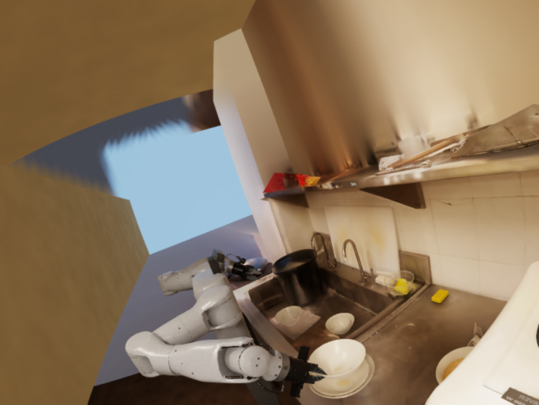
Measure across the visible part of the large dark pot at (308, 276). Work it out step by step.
Physical size ~ 26.0 cm
Opposite edges: (280, 282), (320, 273)
Size in the image = sqrt((320 - 280)**2 + (282 - 273)**2) = 41 px
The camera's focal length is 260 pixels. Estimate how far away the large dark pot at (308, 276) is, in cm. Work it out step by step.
Distance = focal length * physical size / size in the image = 260 * 26.0 / 41 = 164.9 cm
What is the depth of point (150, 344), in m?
0.57
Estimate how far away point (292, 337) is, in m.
1.27
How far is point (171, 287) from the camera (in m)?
1.20
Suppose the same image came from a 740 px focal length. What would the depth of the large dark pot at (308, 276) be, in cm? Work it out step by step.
Distance = focal length * physical size / size in the image = 740 * 26.0 / 41 = 469.3 cm
